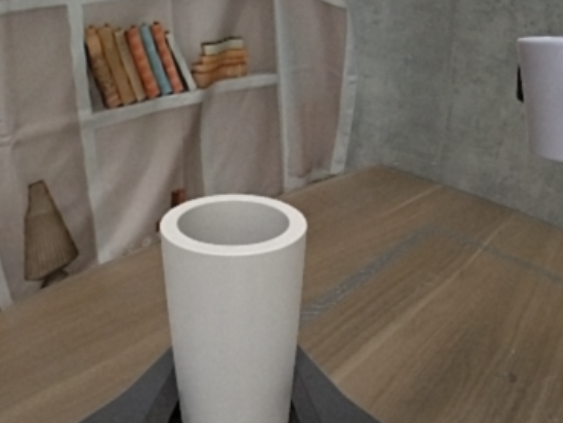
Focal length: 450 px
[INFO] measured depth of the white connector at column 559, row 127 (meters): 0.131
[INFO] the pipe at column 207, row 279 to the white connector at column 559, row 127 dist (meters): 0.129
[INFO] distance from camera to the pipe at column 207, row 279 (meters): 0.069
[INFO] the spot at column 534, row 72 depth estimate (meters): 0.132
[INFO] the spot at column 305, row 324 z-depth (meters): 0.452
